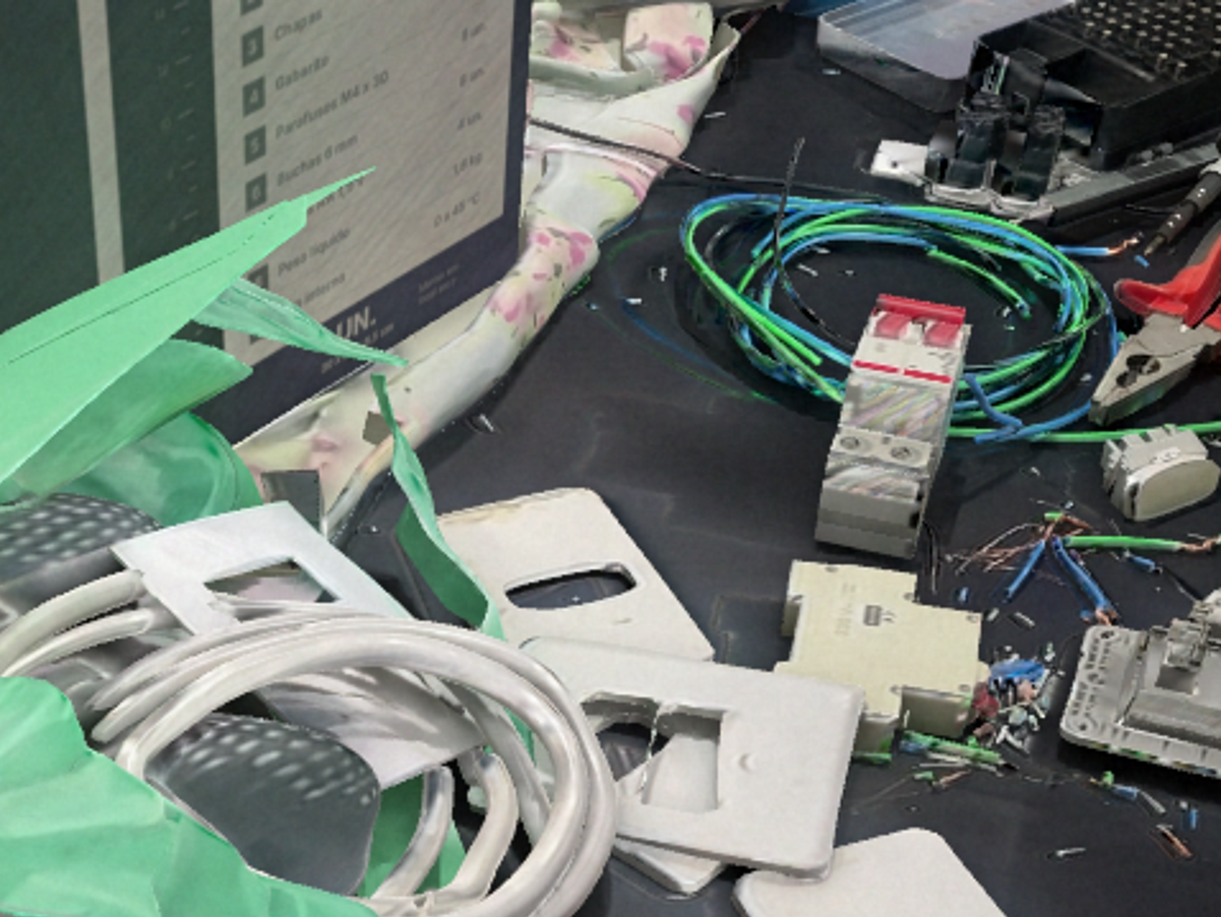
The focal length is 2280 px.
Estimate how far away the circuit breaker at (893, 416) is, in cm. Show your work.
True span ≈ 9.2 cm
Edge pixels: (862, 548), (922, 301)
Span in the image = √((922 - 862)² + (548 - 301)²) = 254 px
Depth = focal length × true span / span in the image = 2280 × 9.2 / 254 = 82.6 cm
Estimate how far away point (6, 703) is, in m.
0.583
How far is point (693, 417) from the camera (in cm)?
91.3
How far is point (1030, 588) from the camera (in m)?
0.825
